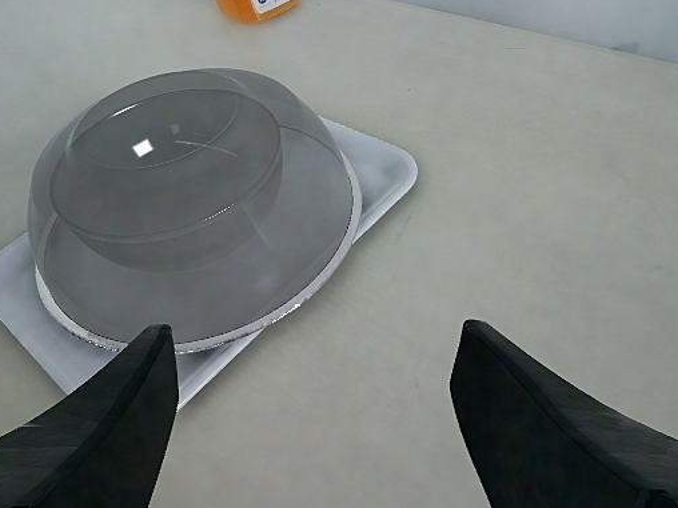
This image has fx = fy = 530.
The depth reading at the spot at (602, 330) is 28 cm.
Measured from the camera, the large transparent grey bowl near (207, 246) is 26 cm away.
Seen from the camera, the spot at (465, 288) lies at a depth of 31 cm.
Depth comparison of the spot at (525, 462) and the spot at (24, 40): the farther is the spot at (24, 40).
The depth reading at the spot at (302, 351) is 29 cm.
